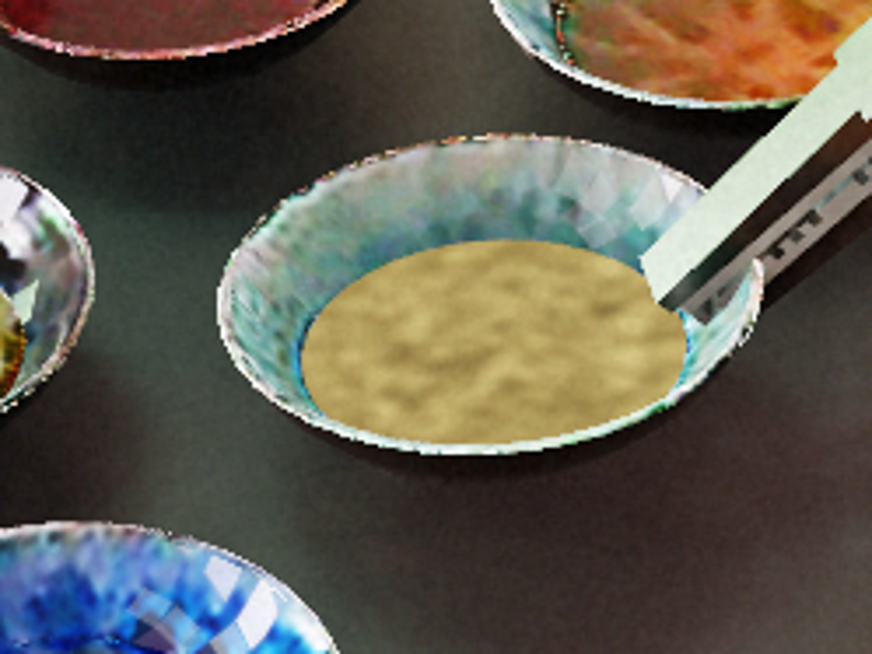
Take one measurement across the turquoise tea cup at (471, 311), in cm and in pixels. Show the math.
True span ≈ 8.4 cm
Edge pixels: (217, 311), (755, 311)
Apparent span = 755 - 217 = 538 px
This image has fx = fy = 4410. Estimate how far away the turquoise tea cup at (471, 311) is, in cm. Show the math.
Depth = focal length * true span / apparent span = 4410 * 8.4 / 538 = 68.9 cm
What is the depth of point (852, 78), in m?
0.675
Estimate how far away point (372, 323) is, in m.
0.703
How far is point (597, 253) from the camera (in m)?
0.715
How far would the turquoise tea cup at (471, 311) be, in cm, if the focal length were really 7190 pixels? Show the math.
Depth = focal length * true span / apparent span = 7190 * 8.4 / 538 = 112.3 cm
